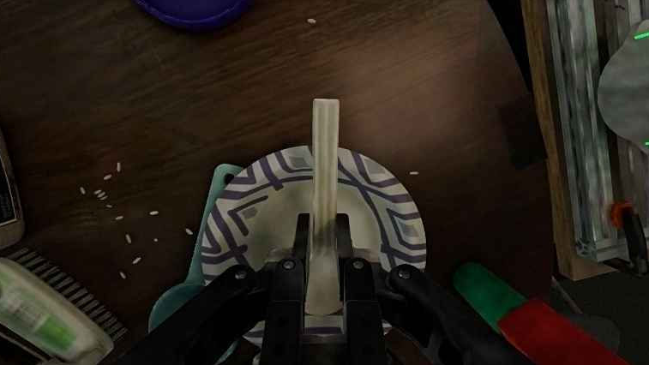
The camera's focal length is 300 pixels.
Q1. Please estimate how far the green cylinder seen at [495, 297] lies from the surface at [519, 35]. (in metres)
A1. 1.451 meters.

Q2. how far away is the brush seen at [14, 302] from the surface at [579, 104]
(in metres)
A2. 0.668 meters.

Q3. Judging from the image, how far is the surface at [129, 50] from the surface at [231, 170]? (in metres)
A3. 0.108 meters.

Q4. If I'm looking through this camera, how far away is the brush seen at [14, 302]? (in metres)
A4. 0.203 meters.

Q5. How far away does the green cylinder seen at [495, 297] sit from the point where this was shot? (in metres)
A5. 0.196 meters.

